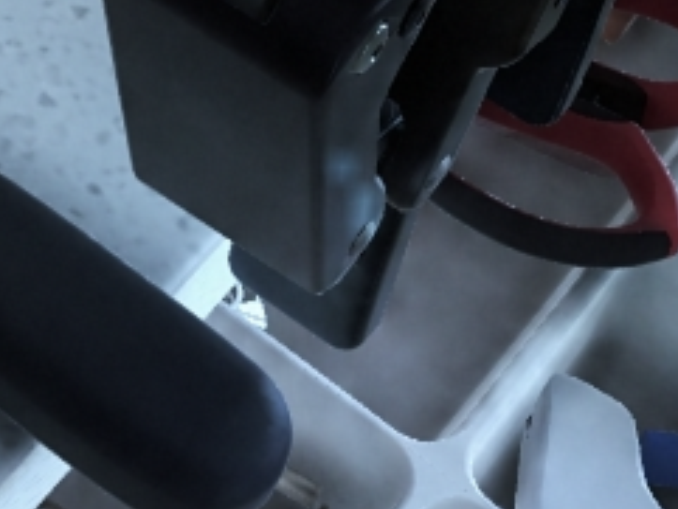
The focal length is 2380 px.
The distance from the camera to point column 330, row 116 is 22.4 centimeters.
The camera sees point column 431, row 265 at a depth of 59.2 centimeters.
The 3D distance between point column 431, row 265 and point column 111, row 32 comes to 35.9 centimeters.
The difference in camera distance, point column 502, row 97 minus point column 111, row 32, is 11.0 centimeters.
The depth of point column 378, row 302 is 31.0 centimeters.
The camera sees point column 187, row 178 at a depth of 25.9 centimeters.
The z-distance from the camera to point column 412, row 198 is 27.9 centimeters.
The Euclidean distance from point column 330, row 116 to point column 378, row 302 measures 8.8 centimeters.
